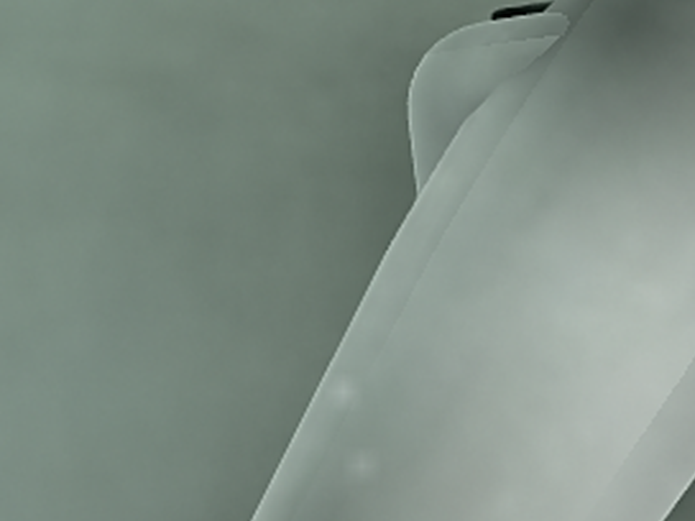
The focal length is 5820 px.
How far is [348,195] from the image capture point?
59.9 cm

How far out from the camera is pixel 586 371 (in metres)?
0.526

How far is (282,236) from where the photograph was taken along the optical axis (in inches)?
23.43

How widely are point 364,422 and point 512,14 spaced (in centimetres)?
4.8

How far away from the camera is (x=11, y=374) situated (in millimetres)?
584

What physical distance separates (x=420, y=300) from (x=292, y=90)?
0.261 ft

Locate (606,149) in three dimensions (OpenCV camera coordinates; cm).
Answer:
(2.4, -1.0, 53.1)

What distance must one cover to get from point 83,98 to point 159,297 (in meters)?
0.027

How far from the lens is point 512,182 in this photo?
532mm

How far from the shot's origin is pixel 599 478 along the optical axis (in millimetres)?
528

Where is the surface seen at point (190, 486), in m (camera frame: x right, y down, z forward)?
(-0.016, 0.022, 0.576)

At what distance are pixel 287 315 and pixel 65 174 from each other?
0.095 ft

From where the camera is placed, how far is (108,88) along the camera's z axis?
0.606 metres

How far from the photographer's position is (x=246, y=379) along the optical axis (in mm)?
584

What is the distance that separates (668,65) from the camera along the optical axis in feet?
1.754

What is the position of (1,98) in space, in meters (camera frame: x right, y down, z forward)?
(-0.036, -0.017, 0.605)
